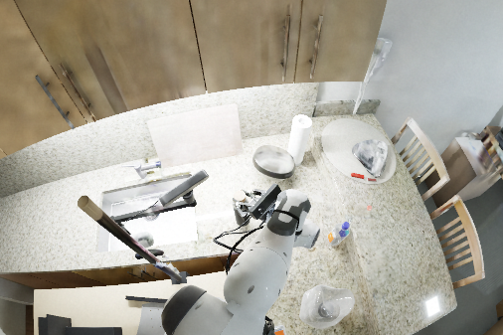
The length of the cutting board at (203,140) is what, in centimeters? ~45.9 cm
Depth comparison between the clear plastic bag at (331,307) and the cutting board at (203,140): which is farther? the cutting board
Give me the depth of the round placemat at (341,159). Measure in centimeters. ~109.6 cm
